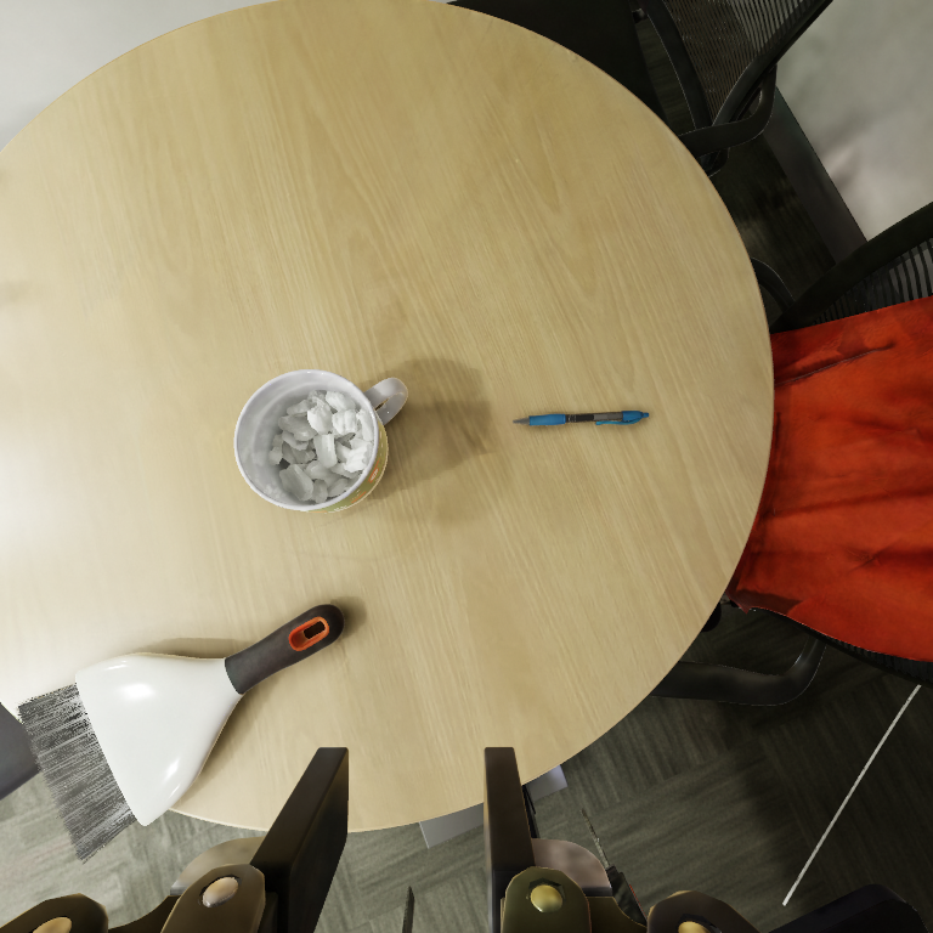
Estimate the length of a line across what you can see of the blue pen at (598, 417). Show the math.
True size ≈ 13.7 cm
Endpoints: (514, 419), (647, 417)
Size in pixels = √((647 − 514)² + (419 − 417)²) = 133 px
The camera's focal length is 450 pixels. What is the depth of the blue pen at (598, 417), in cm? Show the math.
Distance = focal length × true size ÷ size in pixels = 450 × 13.7 ÷ 133 = 46.4 cm
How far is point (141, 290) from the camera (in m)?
0.489
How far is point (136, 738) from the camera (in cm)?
39.1
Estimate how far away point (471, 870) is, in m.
1.048
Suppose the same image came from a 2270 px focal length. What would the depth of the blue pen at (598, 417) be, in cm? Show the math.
Distance = focal length × true size ÷ size in pixels = 2270 × 13.7 ÷ 133 = 233.8 cm
